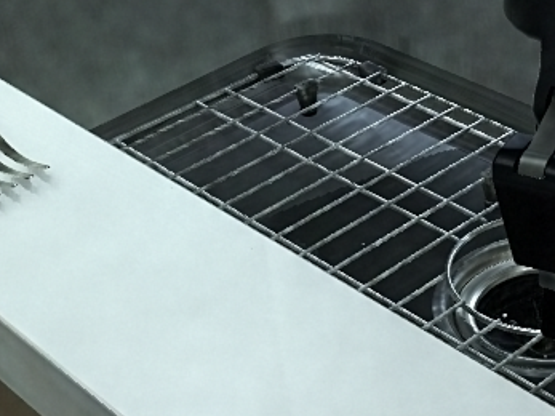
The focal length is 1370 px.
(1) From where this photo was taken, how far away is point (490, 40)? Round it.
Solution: Around 38 inches.
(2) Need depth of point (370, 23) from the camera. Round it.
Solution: Around 41 inches.
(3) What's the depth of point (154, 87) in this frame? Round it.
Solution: Around 40 inches.
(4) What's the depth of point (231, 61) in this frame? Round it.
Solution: Around 41 inches.
